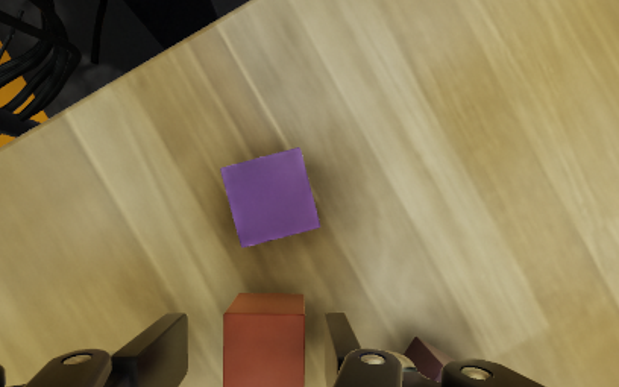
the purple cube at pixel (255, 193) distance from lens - 101 millimetres
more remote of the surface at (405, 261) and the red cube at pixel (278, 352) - the surface at (405, 261)
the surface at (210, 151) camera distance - 126 millimetres
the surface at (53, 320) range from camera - 121 millimetres
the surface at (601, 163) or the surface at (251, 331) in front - the surface at (251, 331)
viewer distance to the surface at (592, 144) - 131 millimetres
